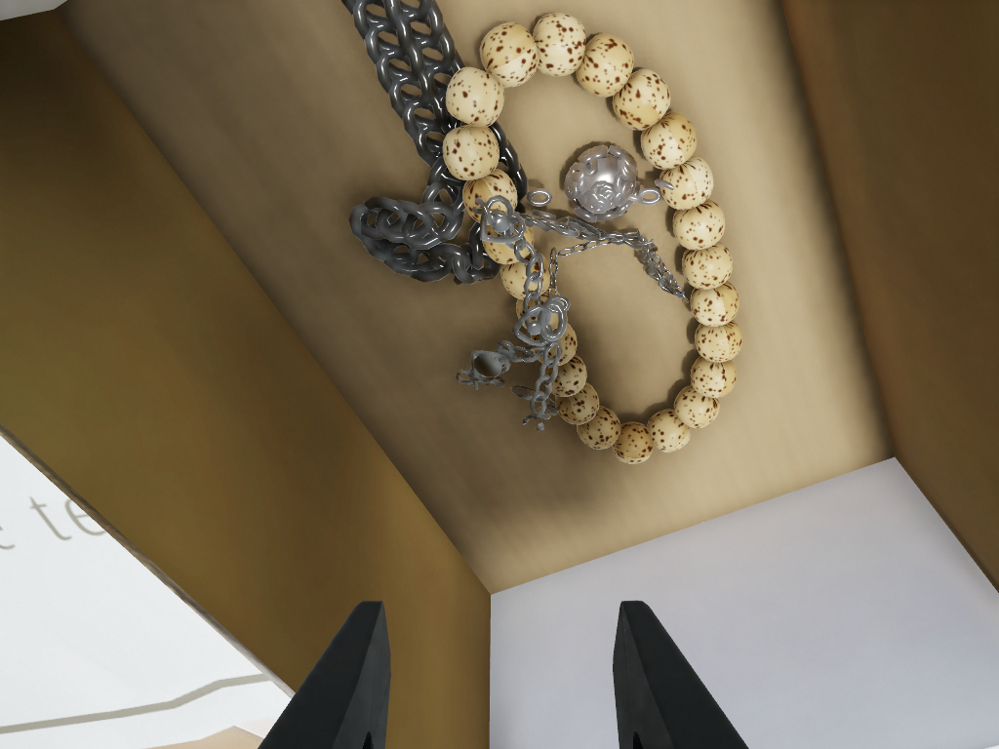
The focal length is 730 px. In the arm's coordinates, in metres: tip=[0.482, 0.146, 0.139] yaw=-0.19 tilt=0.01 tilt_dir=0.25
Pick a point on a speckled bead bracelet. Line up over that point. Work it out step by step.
Speckled bead bracelet: pixel (472, 149)
Where the gripper would land: (497, 369)
Gap right in the picture ≈ -0.004 m
Gap up in the picture ≈ 0.047 m
Picture right, in the arm's axes = (cos(yaw), sin(yaw)) = (cos(-0.19), sin(-0.19)) = (0.982, -0.189)
Picture up, in the arm's axes = (-sin(yaw), cos(yaw)) = (0.189, 0.982)
Move = gap right * picture right + gap up * picture up = -0.004 * (0.982, -0.189) + 0.047 * (0.189, 0.982) = (0.005, 0.047) m
Goal = tip + move = (0.482, 0.146) + (0.005, 0.047) = (0.487, 0.193) m
Distance to move = sqrt(0.005^2 + 0.047^2) = 0.047 m
Lined up to begin with (within 0.02 m)? 0.047 >= 0.02, so no
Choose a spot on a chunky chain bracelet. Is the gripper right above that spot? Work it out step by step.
Chunky chain bracelet: pixel (409, 39)
Where the gripper would land: (497, 369)
Gap right in the picture ≈ -0.015 m
Gap up in the picture ≈ 0.062 m
Picture right, in the arm's axes = (cos(yaw), sin(yaw)) = (cos(-0.19), sin(-0.19)) = (0.982, -0.189)
Picture up, in the arm's axes = (-sin(yaw), cos(yaw)) = (0.189, 0.982)
Move = gap right * picture right + gap up * picture up = -0.015 * (0.982, -0.189) + 0.062 * (0.189, 0.982) = (-0.003, 0.064) m
Goal = tip + move = (0.482, 0.146) + (-0.003, 0.064) = (0.479, 0.210) m
Distance to move = sqrt((-0.003)^2 + 0.064^2) = 0.064 m
Lined up (within 0.02 m)? 0.064 >= 0.02, so no
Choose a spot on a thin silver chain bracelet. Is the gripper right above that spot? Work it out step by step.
Thin silver chain bracelet: pixel (503, 220)
Where the gripper would land: (497, 369)
Gap right in the picture ≈ 0.001 m
Gap up in the picture ≈ 0.035 m
Picture right, in the arm's axes = (cos(yaw), sin(yaw)) = (cos(-0.19), sin(-0.19)) = (0.982, -0.189)
Picture up, in the arm's axes = (-sin(yaw), cos(yaw)) = (0.189, 0.982)
Move = gap right * picture right + gap up * picture up = 0.001 * (0.982, -0.189) + 0.035 * (0.189, 0.982) = (0.008, 0.034) m
Goal = tip + move = (0.482, 0.146) + (0.008, 0.034) = (0.490, 0.180) m
Distance to move = sqrt(0.008^2 + 0.034^2) = 0.035 m
Lined up (within 0.02 m)? 0.035 >= 0.02, so no
